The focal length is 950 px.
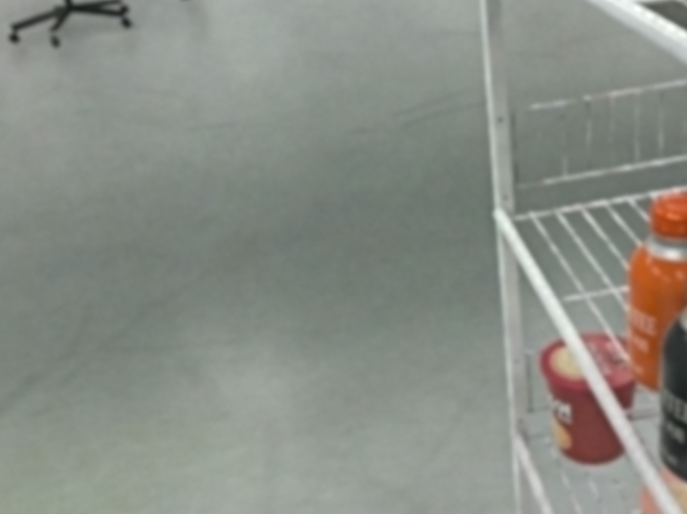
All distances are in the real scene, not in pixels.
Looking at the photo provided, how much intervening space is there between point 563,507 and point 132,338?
1.050 meters

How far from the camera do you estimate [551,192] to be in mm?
2367

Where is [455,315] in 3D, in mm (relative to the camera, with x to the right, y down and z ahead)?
(228, 120, 1911)

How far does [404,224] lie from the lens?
2.344 metres

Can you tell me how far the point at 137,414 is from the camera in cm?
178.4

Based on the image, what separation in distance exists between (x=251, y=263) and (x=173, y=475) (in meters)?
0.770

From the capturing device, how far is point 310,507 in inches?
57.66

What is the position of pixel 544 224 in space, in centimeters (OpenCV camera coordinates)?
(47.2, -7.6, 221.7)

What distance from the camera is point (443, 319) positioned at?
1907mm

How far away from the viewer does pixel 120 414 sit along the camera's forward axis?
1.794 meters

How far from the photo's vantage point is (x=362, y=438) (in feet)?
5.249

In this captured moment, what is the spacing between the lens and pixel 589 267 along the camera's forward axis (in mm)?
1998

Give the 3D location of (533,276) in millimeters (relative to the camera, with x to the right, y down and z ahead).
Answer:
(159, 16, 785)

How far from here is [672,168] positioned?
2.379 meters

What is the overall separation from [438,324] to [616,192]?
0.696 m
